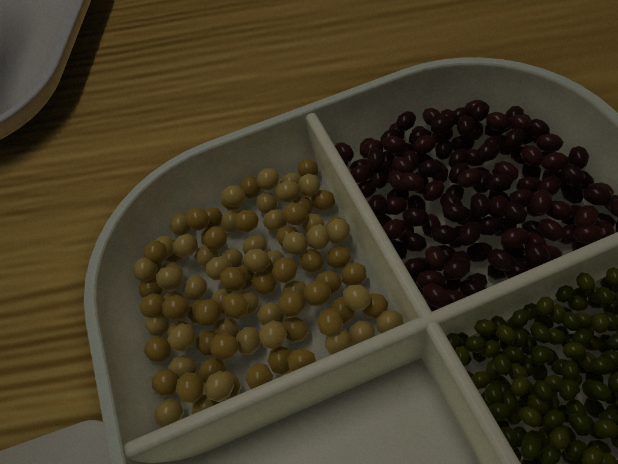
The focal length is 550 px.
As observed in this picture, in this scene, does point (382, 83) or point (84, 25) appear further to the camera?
point (84, 25)

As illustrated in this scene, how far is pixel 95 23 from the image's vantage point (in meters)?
0.243

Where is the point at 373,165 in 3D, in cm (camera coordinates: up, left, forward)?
(2.0, -1.9, 16.1)

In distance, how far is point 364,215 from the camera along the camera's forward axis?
0.145 meters

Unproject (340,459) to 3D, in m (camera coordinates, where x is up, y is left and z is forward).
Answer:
(-0.054, -0.007, 0.130)

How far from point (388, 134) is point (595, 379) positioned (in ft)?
0.288

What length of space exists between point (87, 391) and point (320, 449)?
0.066 meters

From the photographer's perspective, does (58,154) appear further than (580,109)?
Yes

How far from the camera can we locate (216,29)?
231 mm

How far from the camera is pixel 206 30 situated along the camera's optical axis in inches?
9.09

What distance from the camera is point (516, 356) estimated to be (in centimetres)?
12.8

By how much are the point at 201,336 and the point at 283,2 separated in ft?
0.515

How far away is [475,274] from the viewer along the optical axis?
0.479ft

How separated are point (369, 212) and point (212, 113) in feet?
0.286

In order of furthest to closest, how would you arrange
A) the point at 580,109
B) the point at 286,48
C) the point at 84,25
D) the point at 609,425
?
1. the point at 84,25
2. the point at 286,48
3. the point at 580,109
4. the point at 609,425

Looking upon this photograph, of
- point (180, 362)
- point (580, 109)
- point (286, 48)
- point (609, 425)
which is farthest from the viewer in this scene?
point (286, 48)

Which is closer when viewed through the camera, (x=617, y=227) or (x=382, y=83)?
(x=617, y=227)

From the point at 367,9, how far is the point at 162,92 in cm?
9.0

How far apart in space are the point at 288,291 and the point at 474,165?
7.0cm

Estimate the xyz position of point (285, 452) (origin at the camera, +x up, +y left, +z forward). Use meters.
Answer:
(-0.053, 0.006, 0.132)

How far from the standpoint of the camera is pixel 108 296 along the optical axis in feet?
0.478

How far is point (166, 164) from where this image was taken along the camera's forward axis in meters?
0.161

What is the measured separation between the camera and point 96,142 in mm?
202
